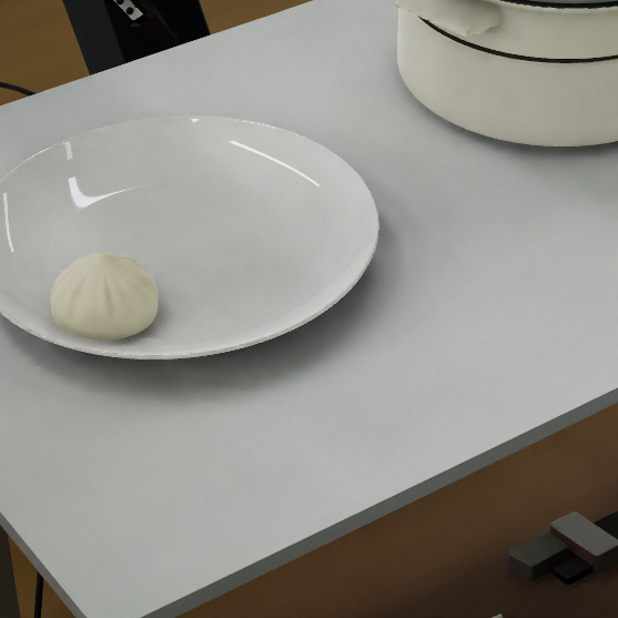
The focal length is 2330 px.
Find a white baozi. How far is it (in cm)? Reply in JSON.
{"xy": [95, 309], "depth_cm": 170.8}
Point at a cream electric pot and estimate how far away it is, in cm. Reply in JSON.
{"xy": [478, 104], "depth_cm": 195.8}
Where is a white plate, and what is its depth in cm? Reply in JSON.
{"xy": [250, 265], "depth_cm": 181.1}
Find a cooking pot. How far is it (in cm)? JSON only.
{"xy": [585, 28], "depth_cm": 190.2}
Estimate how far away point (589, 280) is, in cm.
183.4
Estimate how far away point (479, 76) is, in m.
1.942
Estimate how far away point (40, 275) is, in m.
1.785
